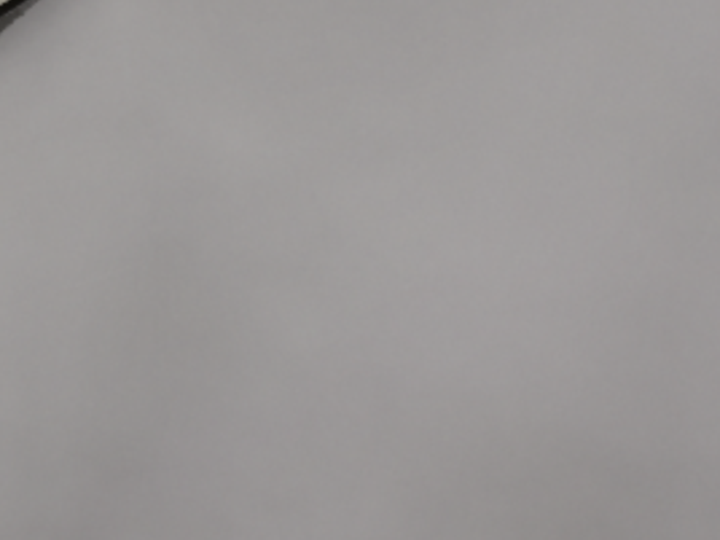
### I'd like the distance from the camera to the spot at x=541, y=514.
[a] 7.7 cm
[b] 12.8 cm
[b]

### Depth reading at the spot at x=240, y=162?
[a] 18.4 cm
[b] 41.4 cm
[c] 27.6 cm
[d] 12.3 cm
[d]

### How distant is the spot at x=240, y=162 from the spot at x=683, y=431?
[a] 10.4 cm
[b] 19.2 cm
[a]

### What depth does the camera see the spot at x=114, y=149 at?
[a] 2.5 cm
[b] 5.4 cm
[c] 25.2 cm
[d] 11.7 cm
[d]

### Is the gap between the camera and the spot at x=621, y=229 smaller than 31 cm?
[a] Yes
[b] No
[a]

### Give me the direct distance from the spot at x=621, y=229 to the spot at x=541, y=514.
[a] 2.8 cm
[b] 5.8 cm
[b]

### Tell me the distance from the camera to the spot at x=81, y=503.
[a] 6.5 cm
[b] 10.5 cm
[b]

